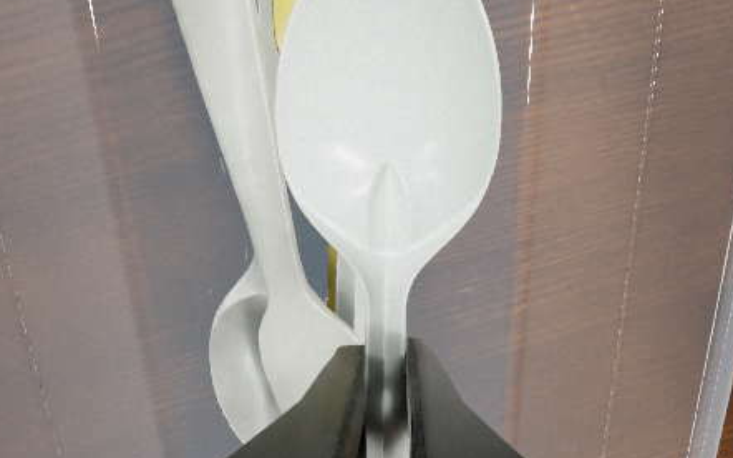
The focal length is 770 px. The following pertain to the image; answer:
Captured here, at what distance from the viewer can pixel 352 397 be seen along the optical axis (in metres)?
0.125

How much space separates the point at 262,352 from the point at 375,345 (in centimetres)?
8.7

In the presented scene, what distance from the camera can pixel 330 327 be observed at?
0.215 m

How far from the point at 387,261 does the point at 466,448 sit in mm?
38

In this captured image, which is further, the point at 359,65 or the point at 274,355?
the point at 274,355

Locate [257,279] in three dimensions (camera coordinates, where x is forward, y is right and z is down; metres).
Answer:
(0.215, -0.030, 0.014)

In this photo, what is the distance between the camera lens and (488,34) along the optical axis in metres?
0.113

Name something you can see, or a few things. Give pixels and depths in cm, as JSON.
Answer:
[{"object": "white spoon", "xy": [407, 29], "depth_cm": 12.0}]

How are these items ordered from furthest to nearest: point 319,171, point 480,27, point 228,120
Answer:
1. point 228,120
2. point 319,171
3. point 480,27

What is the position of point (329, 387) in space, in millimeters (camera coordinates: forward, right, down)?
(130, -6, 26)

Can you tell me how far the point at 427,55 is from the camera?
123mm

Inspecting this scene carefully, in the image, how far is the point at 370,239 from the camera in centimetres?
13.4

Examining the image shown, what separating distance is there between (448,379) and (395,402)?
0.078 feet

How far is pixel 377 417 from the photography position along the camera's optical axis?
154mm

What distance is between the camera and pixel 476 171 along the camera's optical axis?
0.426 ft

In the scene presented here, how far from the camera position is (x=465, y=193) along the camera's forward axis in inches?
5.20

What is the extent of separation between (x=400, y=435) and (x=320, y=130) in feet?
0.219
